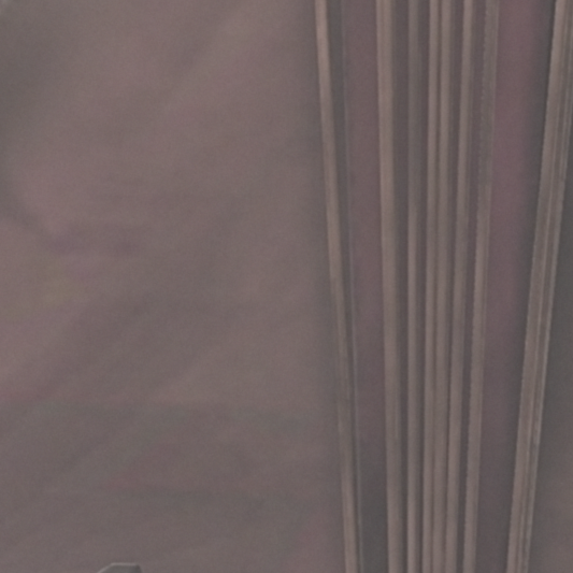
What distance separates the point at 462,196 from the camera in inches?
6.48

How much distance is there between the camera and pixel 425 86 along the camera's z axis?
0.160m

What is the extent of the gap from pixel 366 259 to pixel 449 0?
0.141 feet

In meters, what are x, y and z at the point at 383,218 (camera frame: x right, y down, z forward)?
(0.014, -0.010, 0.169)

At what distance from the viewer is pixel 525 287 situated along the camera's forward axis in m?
0.178

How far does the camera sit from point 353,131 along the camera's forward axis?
0.169m

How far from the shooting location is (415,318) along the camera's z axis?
0.176 meters

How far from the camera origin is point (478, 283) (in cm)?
17.1

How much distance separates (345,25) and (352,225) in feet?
0.102

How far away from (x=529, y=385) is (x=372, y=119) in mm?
49

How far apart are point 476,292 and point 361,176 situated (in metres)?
0.024

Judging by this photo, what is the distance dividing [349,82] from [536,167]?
3.0cm

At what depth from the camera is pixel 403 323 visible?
0.179 m

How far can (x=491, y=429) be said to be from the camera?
0.187 metres

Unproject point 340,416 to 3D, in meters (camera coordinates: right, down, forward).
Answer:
(0.009, 0.021, 0.196)

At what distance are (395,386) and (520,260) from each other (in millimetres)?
27

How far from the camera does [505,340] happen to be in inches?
7.09

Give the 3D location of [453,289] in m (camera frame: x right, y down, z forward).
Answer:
(0.025, 0.000, 0.174)
